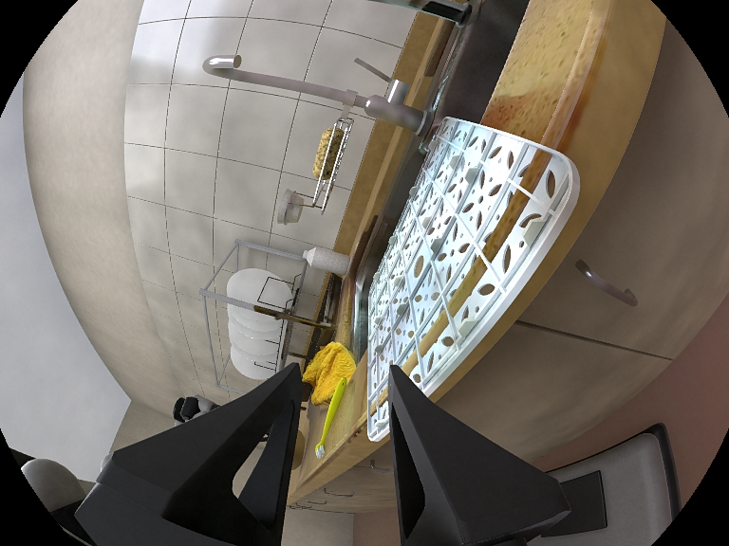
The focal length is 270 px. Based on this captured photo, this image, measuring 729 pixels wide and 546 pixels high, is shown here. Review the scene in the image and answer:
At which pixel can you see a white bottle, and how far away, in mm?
(318, 258), 734 mm

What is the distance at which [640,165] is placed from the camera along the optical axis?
0.368 ft

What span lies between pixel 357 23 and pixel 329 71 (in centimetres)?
14.3

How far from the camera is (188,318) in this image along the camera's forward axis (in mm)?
1044

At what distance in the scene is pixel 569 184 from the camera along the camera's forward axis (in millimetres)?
76

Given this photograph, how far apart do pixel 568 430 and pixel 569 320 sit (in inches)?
19.10

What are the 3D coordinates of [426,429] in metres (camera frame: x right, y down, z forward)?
(0.013, 0.033, 0.050)

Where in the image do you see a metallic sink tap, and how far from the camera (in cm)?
(403, 117), 42.4 cm

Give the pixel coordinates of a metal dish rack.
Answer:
[288,317]

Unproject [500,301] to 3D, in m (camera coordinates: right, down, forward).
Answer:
(0.057, 0.012, 0.104)

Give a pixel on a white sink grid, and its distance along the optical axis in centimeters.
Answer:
(425, 234), 22.4 centimeters

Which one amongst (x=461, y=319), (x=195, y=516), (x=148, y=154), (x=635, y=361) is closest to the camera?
(x=195, y=516)

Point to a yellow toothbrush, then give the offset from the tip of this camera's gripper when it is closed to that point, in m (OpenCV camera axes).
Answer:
(330, 412), offset (-0.044, 0.175, 0.280)

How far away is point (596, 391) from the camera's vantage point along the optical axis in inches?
12.35

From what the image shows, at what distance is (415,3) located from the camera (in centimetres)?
28.4

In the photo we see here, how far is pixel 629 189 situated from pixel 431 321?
0.596 ft

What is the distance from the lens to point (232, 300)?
0.60m

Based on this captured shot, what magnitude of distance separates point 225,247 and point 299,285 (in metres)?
0.33

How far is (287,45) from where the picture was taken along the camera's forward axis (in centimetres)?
47.5

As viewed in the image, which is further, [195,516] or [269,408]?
[269,408]

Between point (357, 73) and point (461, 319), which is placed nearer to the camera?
point (461, 319)

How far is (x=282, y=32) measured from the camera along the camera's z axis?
0.45m
